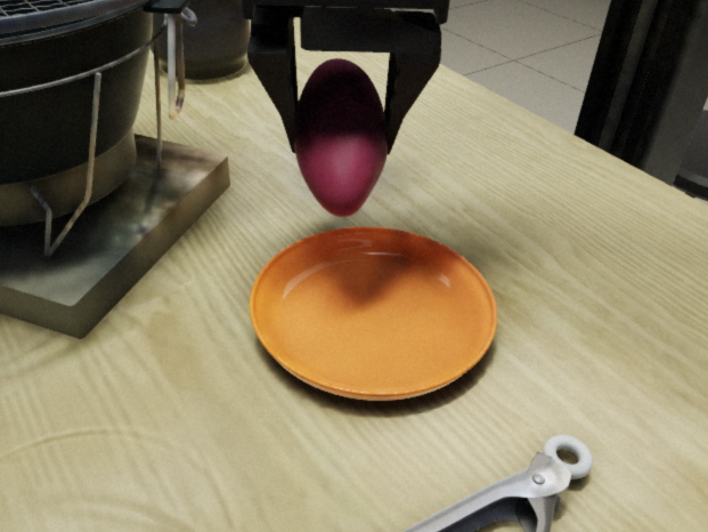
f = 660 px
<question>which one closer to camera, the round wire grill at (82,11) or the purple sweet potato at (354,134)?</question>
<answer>The round wire grill.</answer>
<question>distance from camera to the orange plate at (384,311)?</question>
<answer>Roughly 421 mm.</answer>
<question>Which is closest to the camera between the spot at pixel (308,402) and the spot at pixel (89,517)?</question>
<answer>The spot at pixel (89,517).</answer>
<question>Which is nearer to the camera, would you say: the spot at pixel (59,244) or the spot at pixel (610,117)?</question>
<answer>The spot at pixel (59,244).</answer>
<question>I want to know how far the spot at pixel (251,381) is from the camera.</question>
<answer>Roughly 377 mm.</answer>
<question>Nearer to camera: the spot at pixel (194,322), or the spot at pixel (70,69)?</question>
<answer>The spot at pixel (70,69).</answer>
